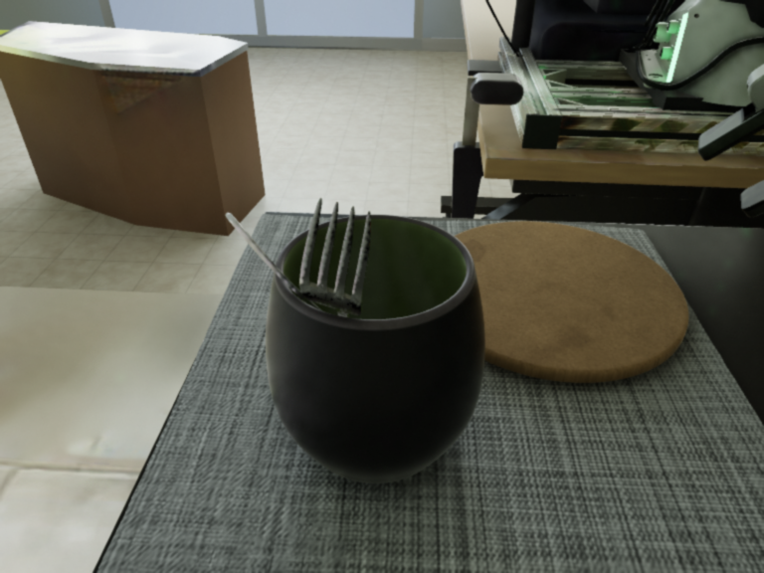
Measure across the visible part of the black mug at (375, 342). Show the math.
True span ≈ 12.8 cm
Edge pixels: (375, 214), (375, 483)
Apparent span = 483 − 214 = 269 px
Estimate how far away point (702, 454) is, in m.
0.31
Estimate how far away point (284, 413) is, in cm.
26.2
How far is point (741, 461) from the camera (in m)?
0.30
